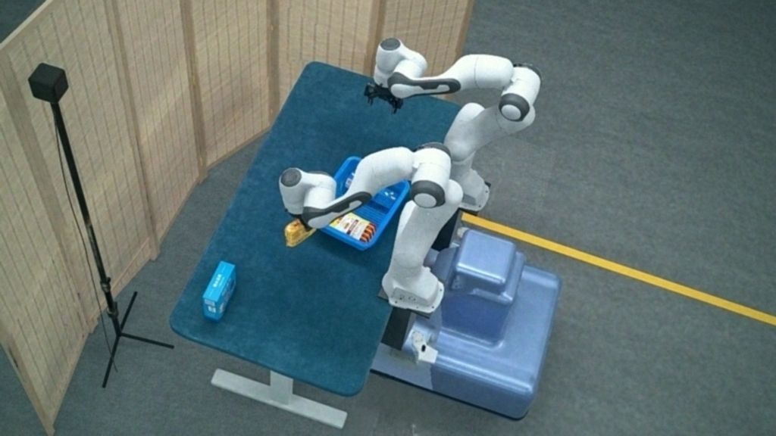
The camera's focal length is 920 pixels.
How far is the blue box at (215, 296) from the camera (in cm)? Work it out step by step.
Physical span ~ 20.6 cm
Edges: (206, 317), (232, 264)
Span in pixels = sqrt((232 - 206)**2 + (317 - 264)**2) = 59 px
Distance = focal length * physical span / span in pixels = 920 * 20.6 / 59 = 321.2 cm
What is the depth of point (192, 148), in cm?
415.0
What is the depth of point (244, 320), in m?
3.197
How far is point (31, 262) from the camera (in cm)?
306.6
